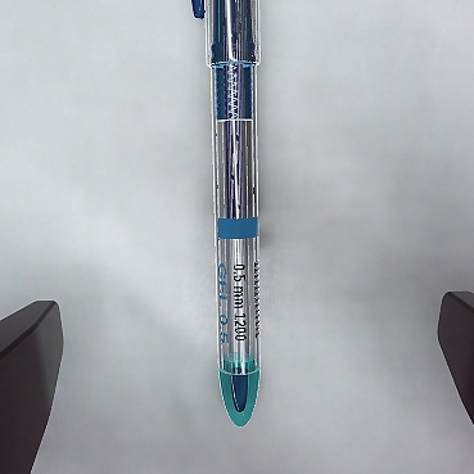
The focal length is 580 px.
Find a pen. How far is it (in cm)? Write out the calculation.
Location: (240, 143)
Edge pixels: (233, 61), (238, 426)
Apparent size = √((238 − 233)² + (426 − 61)²) = 365 px
True size ≈ 8.4 cm
Depth = focal length × true size / apparent size = 580 × 8.4 / 365 = 13.3 cm
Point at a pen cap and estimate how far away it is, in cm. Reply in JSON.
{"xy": [228, 13], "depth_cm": 12.1}
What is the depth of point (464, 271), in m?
0.142
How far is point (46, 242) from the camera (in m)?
0.142
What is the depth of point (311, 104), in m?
0.136
